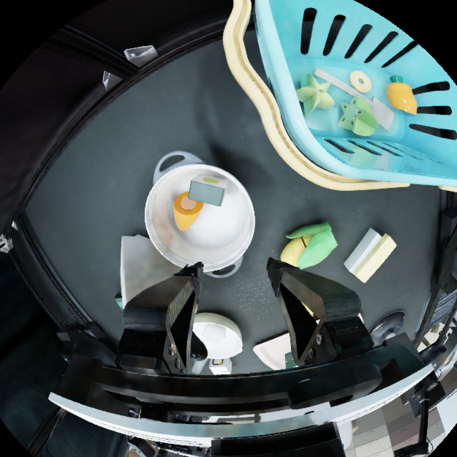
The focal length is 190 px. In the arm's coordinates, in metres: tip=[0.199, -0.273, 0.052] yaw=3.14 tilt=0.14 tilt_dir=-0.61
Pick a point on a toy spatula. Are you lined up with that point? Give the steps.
Toy spatula: at (380, 115)
Spot straight below the gripper: (239, 219)
Gap right in the picture ≈ 0.186 m
Gap up in the picture ≈ 0.160 m
Picture right, in the arm's axes = (cos(yaw), sin(yaw)) = (cos(3.14), sin(3.14)) = (-1.000, 0.002)
Picture up, in the arm's axes = (-sin(yaw), cos(yaw)) = (-0.002, -1.000)
Move = gap right × picture right + gap up × picture up = 0.186 × (-1.000, 0.002) + 0.160 × (-0.002, -1.000) = (-0.186, -0.160) m
Goal = tip + move = (0.199, -0.273) + (-0.186, -0.160) = (0.013, -0.433) m
Distance to move = √((-0.186)² + (-0.160)²) = 0.245 m
Lined up (within 0.02 m)? 0.245 ≥ 0.02, so no
